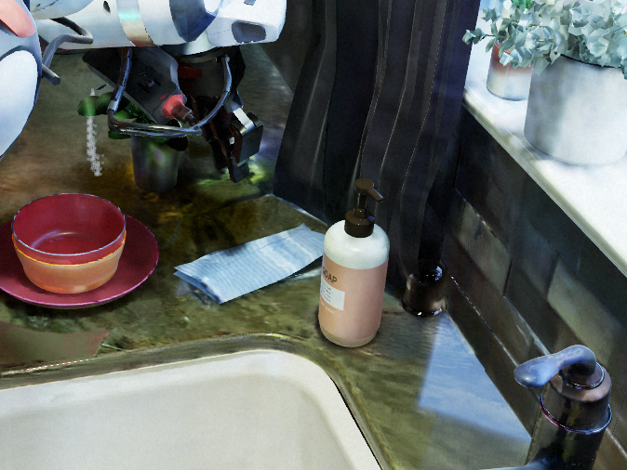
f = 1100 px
If I'm looking through this camera, how far away is the cloth at <287, 257> (centimeters)? Tell me briefly.
123.7 centimetres from the camera.
distance camera the potted plant at <568, 107>
I need it in centimeters. Tell me briefly.
90.5 centimetres, roughly.
Less than 86 centimetres between the lens and the hand soap pump bottle at <348, 255>? Yes or no?
no
I want to know how far the bowl at <51, 280> is from the camera. I need it in centimeters. Tell me briefly.
It's roughly 114.4 centimetres from the lens.
If you measured from the camera, would the surface at <243, 161> or the surface at <128, 16> be closer? Tell me briefly.
The surface at <128, 16>, it seems.
What's the z-distance of the surface at <355, 235> from the camera (centimeters)? Tell me briefly.
Around 107.6 centimetres.
Depth to the surface at <275, 1>, please. I need it in centimeters. Tell me briefly.
It's roughly 103.8 centimetres from the lens.
Please estimate how far the bowl at <51, 280> lies from the surface at <579, 56>. I need it in centimeters. Tell me briefly.
About 58.3 centimetres, straight-line.
